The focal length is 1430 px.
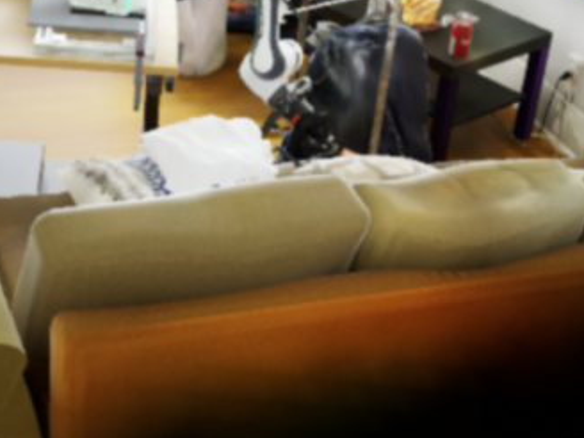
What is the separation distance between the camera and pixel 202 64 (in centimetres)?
542.7

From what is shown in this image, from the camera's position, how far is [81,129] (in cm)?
498.2

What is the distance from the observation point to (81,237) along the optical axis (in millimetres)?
2749

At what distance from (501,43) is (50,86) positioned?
1.640 meters

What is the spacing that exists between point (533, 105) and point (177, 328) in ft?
8.711

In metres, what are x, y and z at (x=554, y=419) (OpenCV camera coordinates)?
(0.623, 0.475, 3.383)

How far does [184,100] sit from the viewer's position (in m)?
5.257

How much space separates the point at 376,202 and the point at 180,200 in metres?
0.425

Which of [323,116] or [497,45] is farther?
[497,45]

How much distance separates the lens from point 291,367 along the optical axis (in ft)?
9.837

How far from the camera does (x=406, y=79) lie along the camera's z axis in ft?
14.045

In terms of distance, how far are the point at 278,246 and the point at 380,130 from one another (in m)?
1.338

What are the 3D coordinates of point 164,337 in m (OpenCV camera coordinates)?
(-0.252, 0.235, 2.836)

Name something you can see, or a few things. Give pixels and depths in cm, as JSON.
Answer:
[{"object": "white cloth", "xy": [209, 139], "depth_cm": 362.9}, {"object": "orange snack bag", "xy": [417, 9], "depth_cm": 494.3}]

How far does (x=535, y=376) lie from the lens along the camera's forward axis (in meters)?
3.283

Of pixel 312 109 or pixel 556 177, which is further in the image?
pixel 312 109

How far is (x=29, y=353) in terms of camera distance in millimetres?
2979

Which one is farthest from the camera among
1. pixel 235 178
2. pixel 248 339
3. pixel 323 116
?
pixel 323 116
